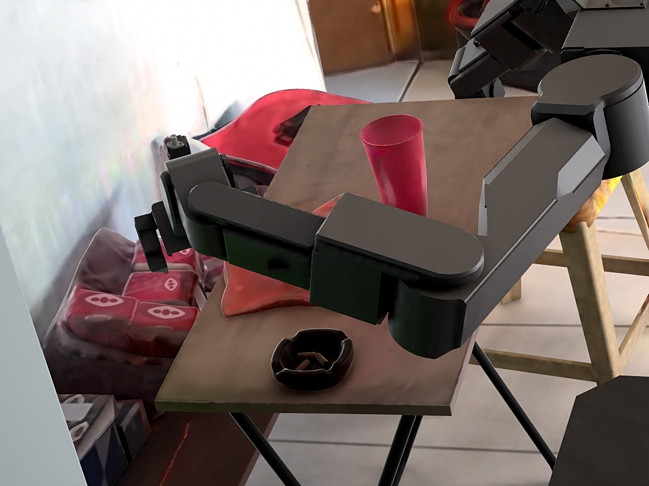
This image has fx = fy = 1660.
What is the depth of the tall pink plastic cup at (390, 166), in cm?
230.6
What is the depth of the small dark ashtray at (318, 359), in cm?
210.5
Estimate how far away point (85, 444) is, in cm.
241.4
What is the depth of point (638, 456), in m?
2.57
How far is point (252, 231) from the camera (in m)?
1.71
